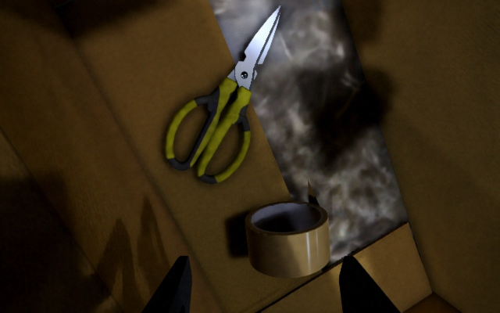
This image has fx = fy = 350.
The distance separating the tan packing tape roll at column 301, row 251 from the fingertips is 0.234 metres.
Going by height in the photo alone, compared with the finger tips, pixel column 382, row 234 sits higher.
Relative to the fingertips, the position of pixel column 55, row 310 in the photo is lower.
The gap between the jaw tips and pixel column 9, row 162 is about 0.091 metres.
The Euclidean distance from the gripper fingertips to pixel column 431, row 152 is 0.321 metres.
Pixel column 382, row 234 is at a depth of 0.488 metres.
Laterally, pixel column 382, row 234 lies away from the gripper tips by 0.179 metres to the right.
